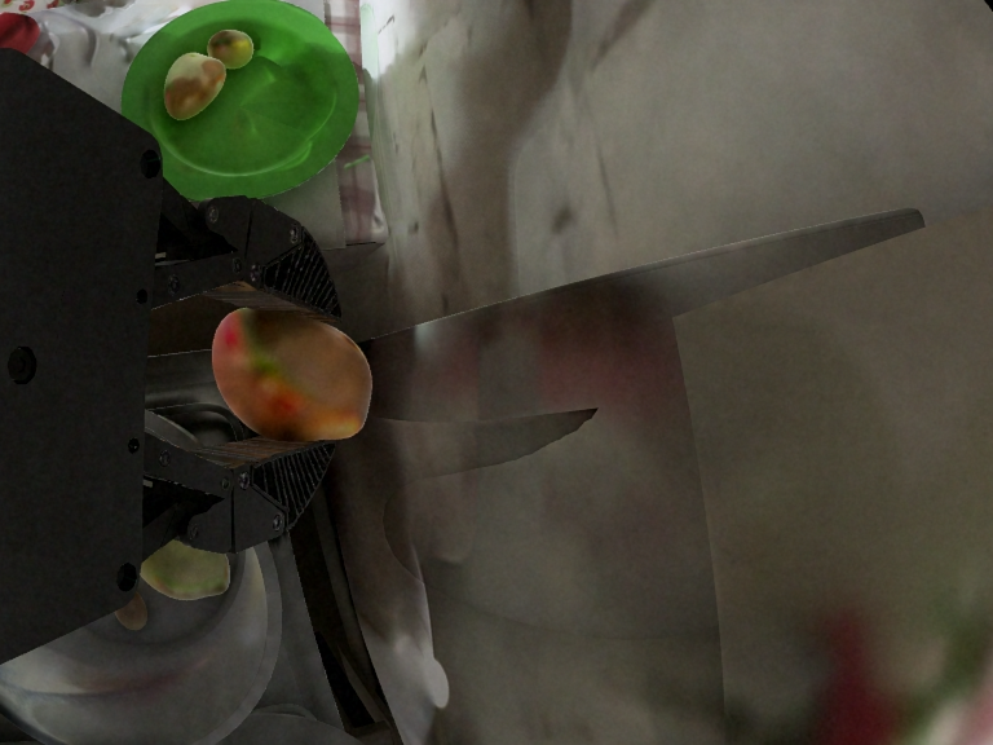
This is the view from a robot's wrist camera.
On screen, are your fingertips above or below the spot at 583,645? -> above
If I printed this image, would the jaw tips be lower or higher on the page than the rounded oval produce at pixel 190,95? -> lower
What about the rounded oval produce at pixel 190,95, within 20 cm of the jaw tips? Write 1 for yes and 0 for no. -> 0
